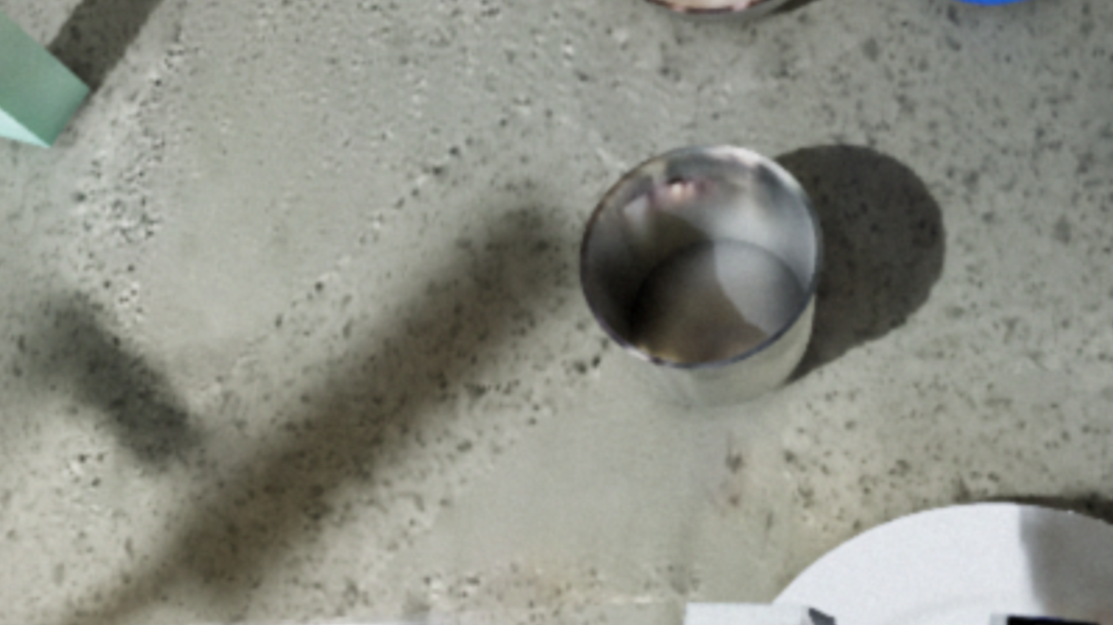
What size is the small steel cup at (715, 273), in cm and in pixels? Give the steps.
Real size: about 10.4 cm
Edge pixels: (620, 178), (800, 358)
Size in pixels = sqrt((800 - 620)^2 + (358 - 178)^2) = 255 px
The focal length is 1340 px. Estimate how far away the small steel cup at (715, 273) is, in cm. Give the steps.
Depth = focal length * real size / size in pixels = 1340 * 10.4 / 255 = 54.7 cm
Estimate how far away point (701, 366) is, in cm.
50.7
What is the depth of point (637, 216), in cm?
56.3
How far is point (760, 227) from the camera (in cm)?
57.9
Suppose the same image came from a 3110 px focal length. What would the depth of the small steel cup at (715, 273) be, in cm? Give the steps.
Depth = focal length * real size / size in pixels = 3110 * 10.4 / 255 = 126.8 cm
